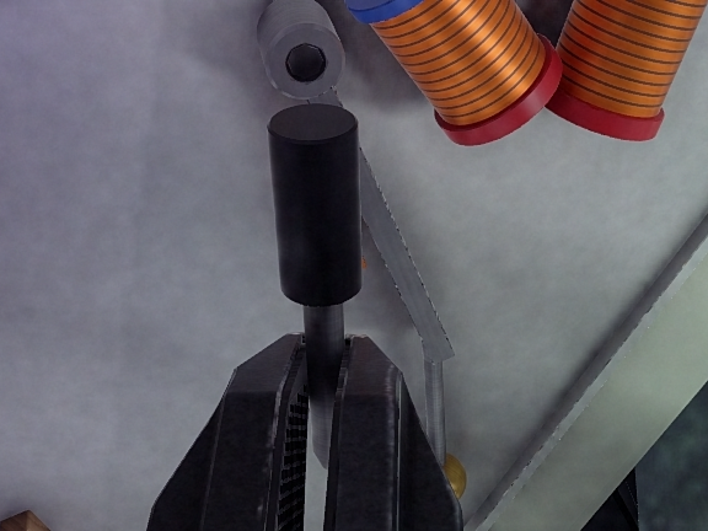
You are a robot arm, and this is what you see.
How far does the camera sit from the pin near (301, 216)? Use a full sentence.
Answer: Looking through the camera, the pin near (301, 216) is about 13.2 centimeters away.
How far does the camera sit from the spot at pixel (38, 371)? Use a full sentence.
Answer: Looking through the camera, the spot at pixel (38, 371) is about 24.5 centimeters away.
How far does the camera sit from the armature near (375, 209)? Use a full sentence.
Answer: Looking through the camera, the armature near (375, 209) is about 21.8 centimeters away.
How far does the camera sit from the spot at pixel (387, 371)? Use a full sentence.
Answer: Looking through the camera, the spot at pixel (387, 371) is about 13.7 centimeters away.
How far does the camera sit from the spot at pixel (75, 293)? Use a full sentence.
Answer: Looking through the camera, the spot at pixel (75, 293) is about 23.5 centimeters away.
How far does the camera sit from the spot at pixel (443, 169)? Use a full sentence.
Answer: Looking through the camera, the spot at pixel (443, 169) is about 23.6 centimeters away.
